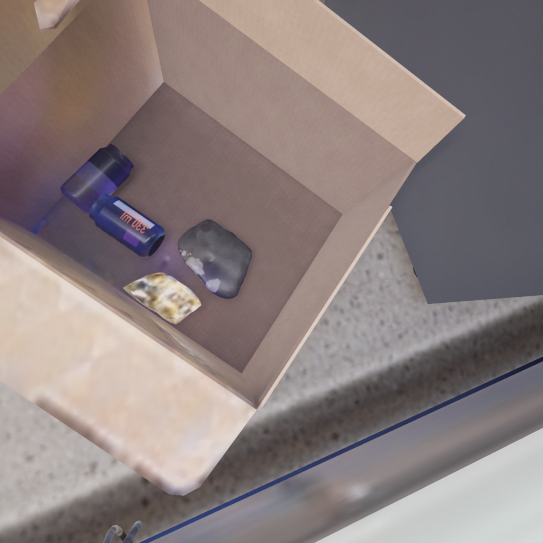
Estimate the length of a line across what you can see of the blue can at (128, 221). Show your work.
True span ≈ 6.5 cm
Opposite edges: (116, 240), (137, 209)
Span in pixels = √((137 - 116)² + (240 - 209)²) = 37 px
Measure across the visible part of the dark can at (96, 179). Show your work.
True span ≈ 12.1 cm
Opposite edges: (73, 202), (123, 153)
Span in pixels = √((123 - 73)² + (202 - 153)²) = 70 px
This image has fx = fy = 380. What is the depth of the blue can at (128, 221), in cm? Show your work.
Depth = focal length × true span / span in pixels = 380 × 6.5 / 37 = 66.8 cm
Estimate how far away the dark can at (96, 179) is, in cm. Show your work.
Depth = focal length × true span / span in pixels = 380 × 12.1 / 70 = 65.7 cm
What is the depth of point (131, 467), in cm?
44.6
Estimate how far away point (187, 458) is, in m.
0.447
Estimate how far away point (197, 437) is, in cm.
44.6
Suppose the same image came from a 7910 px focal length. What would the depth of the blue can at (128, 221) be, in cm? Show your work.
Depth = focal length × true span / span in pixels = 7910 × 6.5 / 37 = 1389.6 cm
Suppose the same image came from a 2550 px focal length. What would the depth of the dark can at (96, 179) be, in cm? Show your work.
Depth = focal length × true span / span in pixels = 2550 × 12.1 / 70 = 440.8 cm
